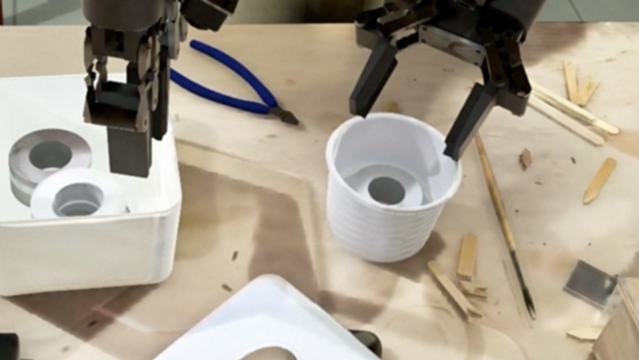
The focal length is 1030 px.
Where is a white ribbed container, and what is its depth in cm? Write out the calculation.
Pixel: (400, 240)
Edge pixels: (393, 112), (393, 261)
Size in pixels = 261 - 112 = 149 px
Real size ≈ 10.8 cm
Distance from the camera = focal length * real size / size in pixels = 1030 * 10.8 / 149 = 74.7 cm
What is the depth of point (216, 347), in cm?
63.2
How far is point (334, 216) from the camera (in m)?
0.726
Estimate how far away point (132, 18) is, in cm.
52.4
